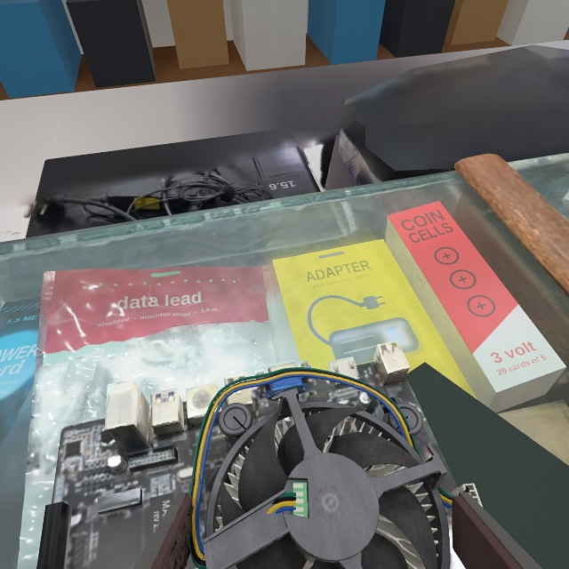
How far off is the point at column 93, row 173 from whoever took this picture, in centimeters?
54.8 cm
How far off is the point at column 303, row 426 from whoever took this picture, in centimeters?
15.4 cm
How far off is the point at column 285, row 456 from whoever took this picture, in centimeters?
16.3 cm
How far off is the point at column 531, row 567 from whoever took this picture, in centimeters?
10.8 cm
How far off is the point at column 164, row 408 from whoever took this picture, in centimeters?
19.6 cm
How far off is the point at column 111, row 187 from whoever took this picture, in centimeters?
52.9 cm
